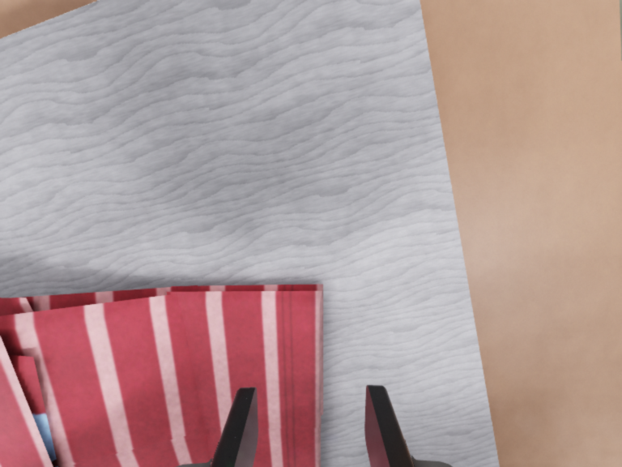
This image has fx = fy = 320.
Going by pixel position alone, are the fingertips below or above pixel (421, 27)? In the picture, the fingertips are below pixel (421, 27).
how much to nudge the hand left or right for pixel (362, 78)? Close to 2.1 cm right.
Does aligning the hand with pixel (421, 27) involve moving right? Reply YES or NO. YES.
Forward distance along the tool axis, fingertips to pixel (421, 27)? Something like 3.6 cm.
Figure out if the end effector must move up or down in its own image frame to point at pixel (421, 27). Direction: up.
